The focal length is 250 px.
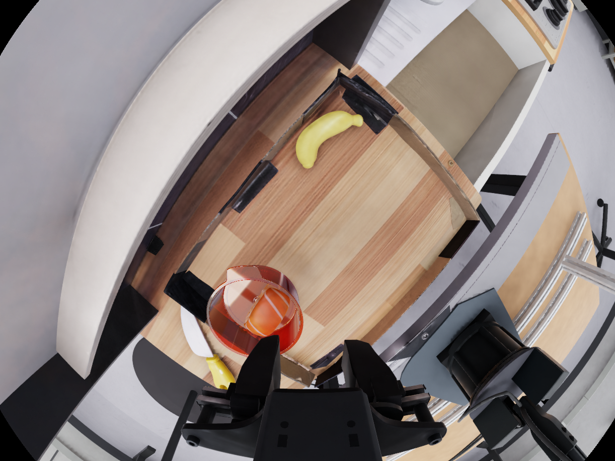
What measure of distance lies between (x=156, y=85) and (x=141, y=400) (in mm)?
1604

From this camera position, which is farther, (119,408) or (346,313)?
(119,408)

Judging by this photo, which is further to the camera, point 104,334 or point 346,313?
point 346,313

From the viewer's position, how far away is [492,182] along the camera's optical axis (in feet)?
1.495

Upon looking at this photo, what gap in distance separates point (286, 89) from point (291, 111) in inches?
0.89

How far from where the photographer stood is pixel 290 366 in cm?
24.6

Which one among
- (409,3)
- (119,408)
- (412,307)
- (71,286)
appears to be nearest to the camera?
(71,286)

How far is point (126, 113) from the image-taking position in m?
0.071

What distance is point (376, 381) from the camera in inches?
3.34

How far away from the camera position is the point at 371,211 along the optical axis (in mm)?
222

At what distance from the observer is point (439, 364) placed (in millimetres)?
257

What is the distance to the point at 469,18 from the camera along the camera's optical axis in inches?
9.71

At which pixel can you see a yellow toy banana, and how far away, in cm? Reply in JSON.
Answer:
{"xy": [322, 123], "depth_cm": 18.6}

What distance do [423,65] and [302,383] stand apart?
1.486ft

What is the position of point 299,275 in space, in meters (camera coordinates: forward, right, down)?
(0.232, -0.008, 0.043)

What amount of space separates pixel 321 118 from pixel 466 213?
174 millimetres

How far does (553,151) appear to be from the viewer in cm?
20.6

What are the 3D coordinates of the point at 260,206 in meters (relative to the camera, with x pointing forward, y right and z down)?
(0.217, -0.042, -0.022)

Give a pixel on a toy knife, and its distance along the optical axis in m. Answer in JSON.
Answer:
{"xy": [223, 372], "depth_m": 0.241}
